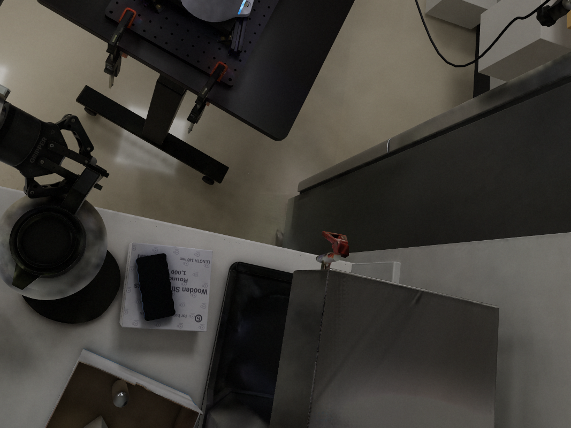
need width of the foam block seen at 150,284
Give it in centimetres.
~5.3 cm

What's your best estimate of how long the foam block seen at 150,284 is? Give it in centimetres.
~10.5 cm

distance from camera to the foam block seen at 150,284? Give it in centimetres.
~80.2 cm

